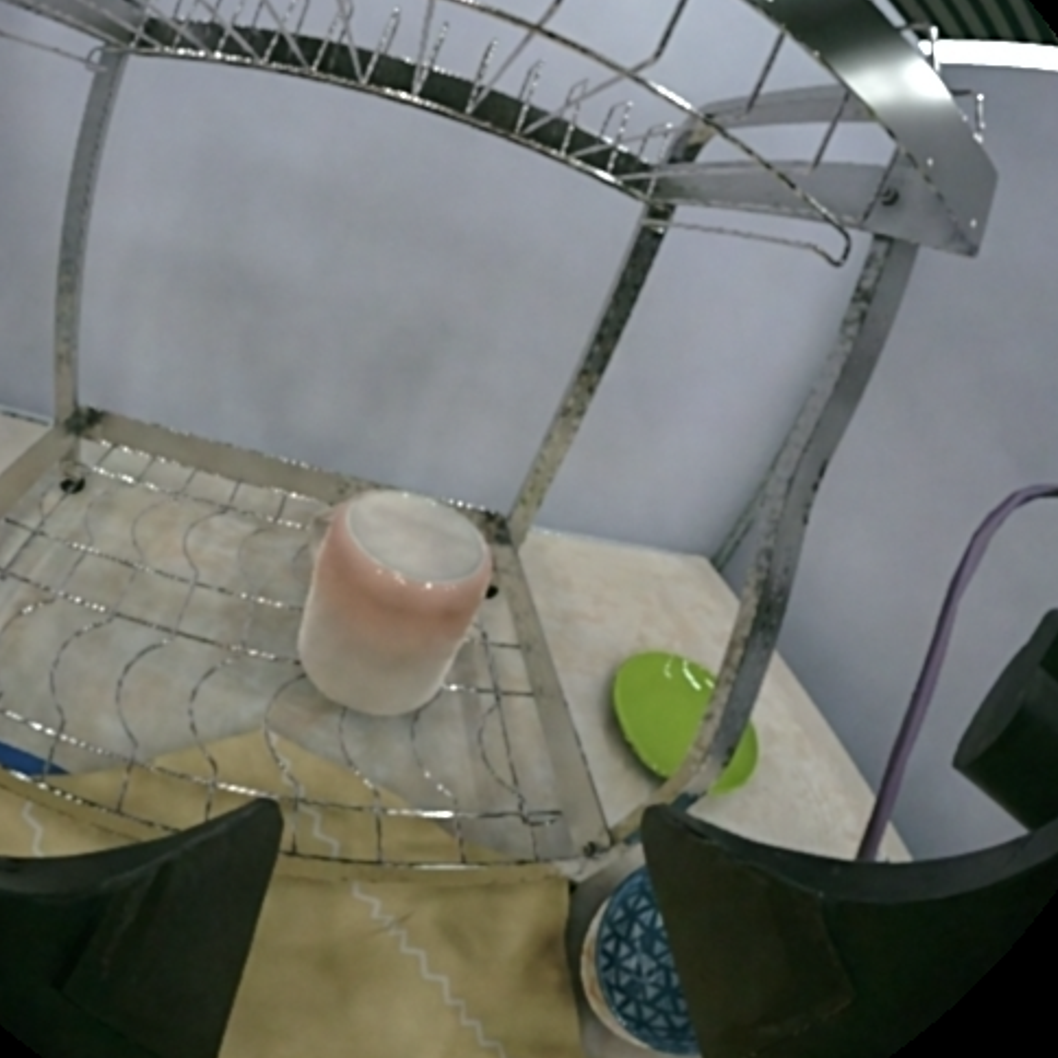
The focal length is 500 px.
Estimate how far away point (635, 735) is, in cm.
33.0
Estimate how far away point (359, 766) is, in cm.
25.3
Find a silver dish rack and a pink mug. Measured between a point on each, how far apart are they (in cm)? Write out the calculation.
Silver dish rack: pixel (897, 197), depth ≈ 11.0 cm
Pink mug: pixel (401, 604), depth ≈ 20.1 cm
Gap in the image plane ≈ 23.0 cm
Depth gap = 20.1 - 11.0 = 9.1 cm
Straight-line distance = sqrt(gap in the image plane^2 + depth gap^2) = sqrt(23.0^2 + 9.1^2) = 24.7 cm
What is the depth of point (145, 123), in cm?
31.6
